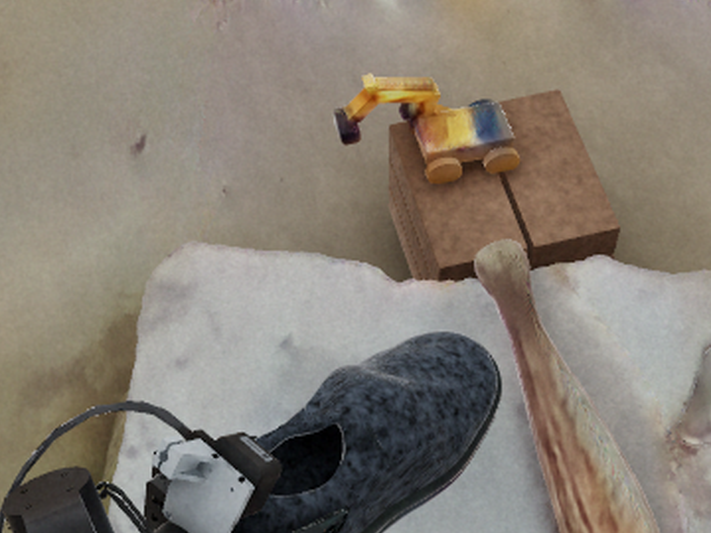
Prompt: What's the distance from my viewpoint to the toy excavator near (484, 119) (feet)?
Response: 5.5 feet

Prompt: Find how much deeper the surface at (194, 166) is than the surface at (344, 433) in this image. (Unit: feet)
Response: 2.9 feet

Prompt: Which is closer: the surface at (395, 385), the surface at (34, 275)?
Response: The surface at (395, 385)

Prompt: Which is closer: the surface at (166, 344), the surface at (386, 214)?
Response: The surface at (166, 344)

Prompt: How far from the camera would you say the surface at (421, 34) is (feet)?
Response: 6.6 feet

